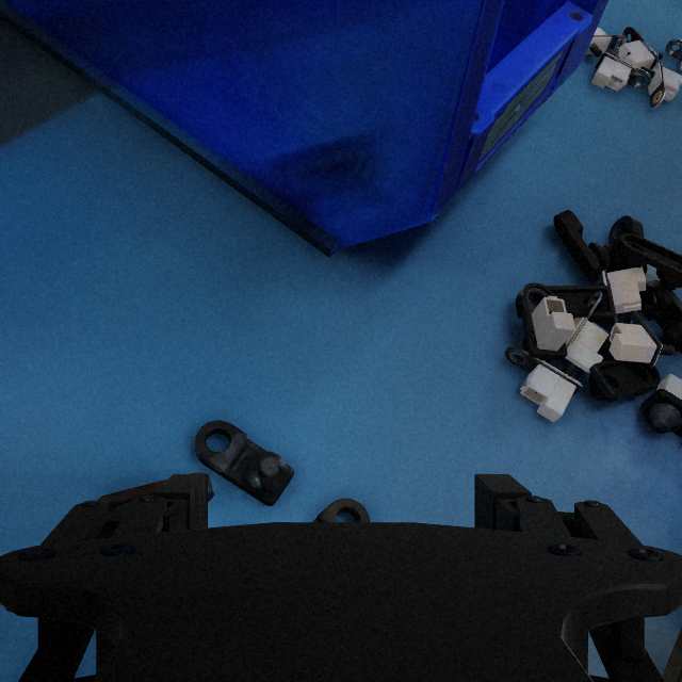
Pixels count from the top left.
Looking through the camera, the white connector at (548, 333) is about 355 mm away.
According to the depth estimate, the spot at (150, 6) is 363 mm from the camera.
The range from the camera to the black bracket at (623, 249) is 400 mm.
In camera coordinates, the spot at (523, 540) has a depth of 100 mm.
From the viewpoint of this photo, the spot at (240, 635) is 68 mm away.
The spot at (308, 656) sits 63 mm from the camera.
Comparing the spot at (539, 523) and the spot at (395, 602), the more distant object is the spot at (539, 523).
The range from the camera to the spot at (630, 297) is 397 mm.
